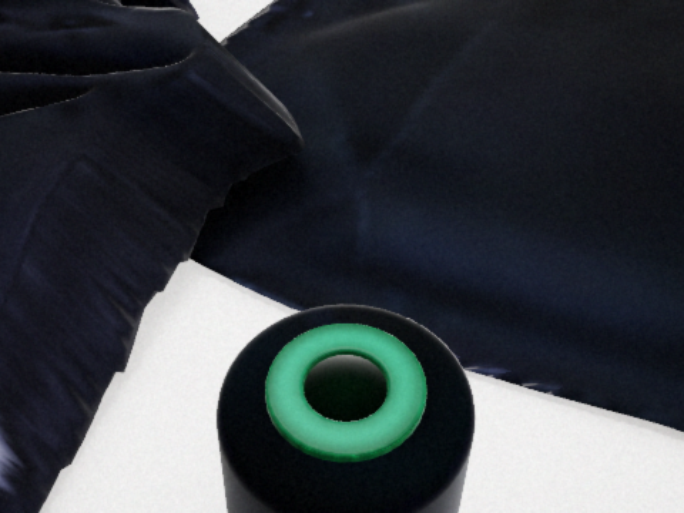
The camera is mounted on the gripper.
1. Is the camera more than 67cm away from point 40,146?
No.
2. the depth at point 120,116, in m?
The camera is 0.277m from point 120,116.
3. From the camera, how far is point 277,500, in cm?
Close to 12.6cm.
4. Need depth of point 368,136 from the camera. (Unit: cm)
It's roughly 35.4cm from the lens.
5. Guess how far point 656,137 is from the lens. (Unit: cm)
Maybe 32.3cm.
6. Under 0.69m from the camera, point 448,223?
Yes.
